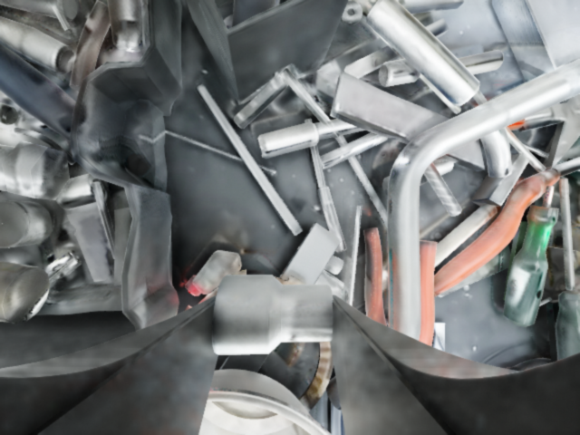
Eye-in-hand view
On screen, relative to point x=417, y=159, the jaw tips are lower.
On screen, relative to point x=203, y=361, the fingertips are higher.
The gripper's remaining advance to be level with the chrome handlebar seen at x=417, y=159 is 12.2 cm.
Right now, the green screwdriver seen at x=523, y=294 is 24.0 cm from the gripper tips.
